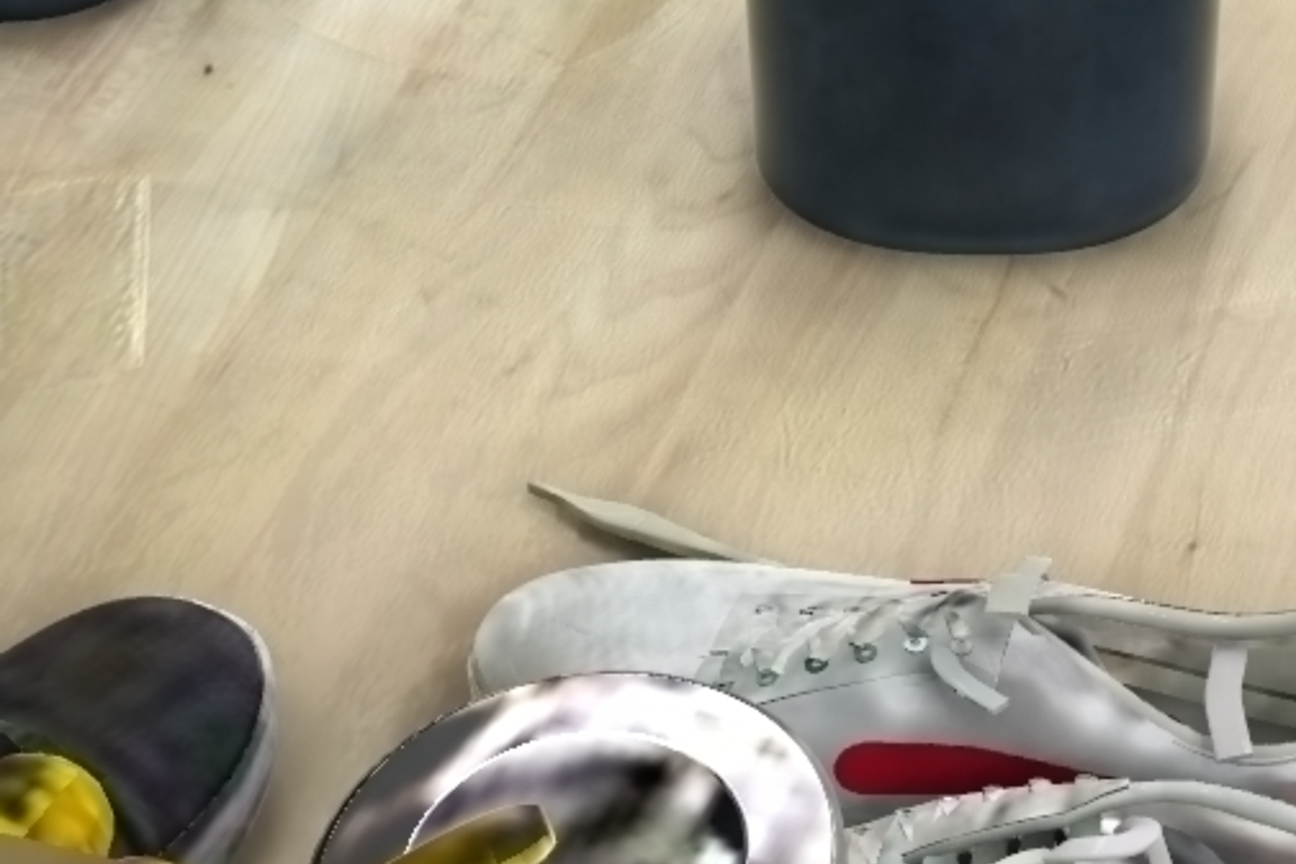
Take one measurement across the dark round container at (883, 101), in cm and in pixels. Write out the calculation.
Actual size ≈ 12.8 cm
Edge pixels: (748, 71), (1215, 69)
Size in the image = sqrt((1215 - 748)^2 + (71 - 69)^2) = 467 px
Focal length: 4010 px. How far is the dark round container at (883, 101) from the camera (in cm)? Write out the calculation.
Distance = focal length * actual size / size in the image = 4010 * 12.8 / 467 = 109.9 cm
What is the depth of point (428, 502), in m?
1.031
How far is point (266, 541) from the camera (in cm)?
102.1
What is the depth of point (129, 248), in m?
1.117
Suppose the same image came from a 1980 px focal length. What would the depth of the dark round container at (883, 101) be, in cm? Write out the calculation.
Distance = focal length * actual size / size in the image = 1980 * 12.8 / 467 = 54.3 cm
